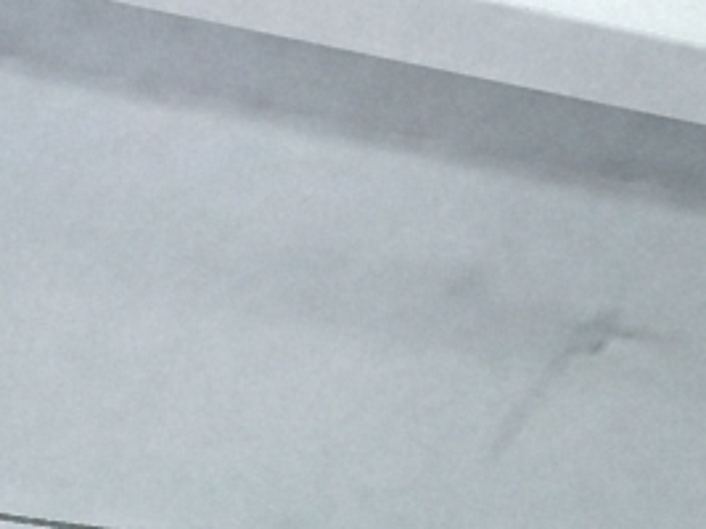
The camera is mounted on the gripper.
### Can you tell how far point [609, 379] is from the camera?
446 millimeters

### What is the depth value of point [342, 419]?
453 millimeters

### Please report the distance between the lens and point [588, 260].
410 millimeters

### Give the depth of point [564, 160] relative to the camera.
384 millimeters

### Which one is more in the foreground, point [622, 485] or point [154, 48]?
Point [154, 48]

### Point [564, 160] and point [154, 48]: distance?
93 millimeters

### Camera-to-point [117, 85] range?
361 millimeters

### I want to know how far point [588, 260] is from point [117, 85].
119 millimeters

